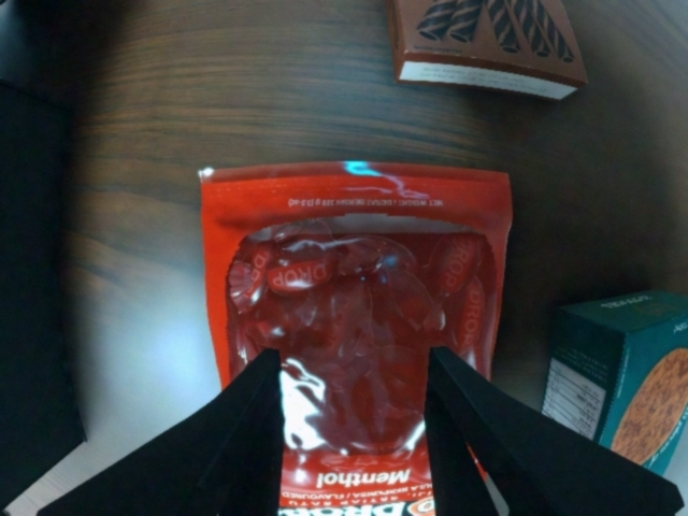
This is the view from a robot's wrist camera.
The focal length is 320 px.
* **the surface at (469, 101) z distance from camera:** 10.6 centimetres.
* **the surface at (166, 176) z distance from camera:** 10.9 centimetres.
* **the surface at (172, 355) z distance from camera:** 11.4 centimetres.
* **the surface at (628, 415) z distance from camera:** 7.0 centimetres.
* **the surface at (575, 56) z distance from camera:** 8.0 centimetres.
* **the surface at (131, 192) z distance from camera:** 10.9 centimetres.
